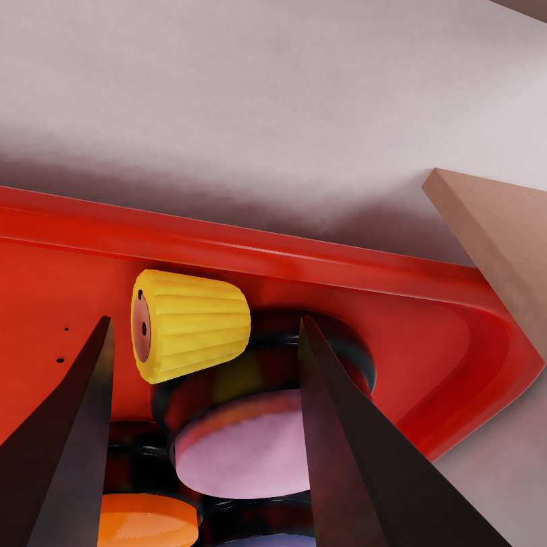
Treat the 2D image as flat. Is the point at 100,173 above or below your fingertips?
Above
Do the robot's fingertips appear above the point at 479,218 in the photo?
No
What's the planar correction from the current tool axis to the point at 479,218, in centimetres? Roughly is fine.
Right 8 cm, up 3 cm
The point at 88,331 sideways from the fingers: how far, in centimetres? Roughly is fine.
Left 4 cm
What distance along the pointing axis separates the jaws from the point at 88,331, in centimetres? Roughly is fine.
Approximately 2 cm
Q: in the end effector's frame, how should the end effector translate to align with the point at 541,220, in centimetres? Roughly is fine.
Right 11 cm, up 2 cm
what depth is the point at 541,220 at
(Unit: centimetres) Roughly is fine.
Approximately 15 cm
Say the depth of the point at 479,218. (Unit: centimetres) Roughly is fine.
Approximately 14 cm
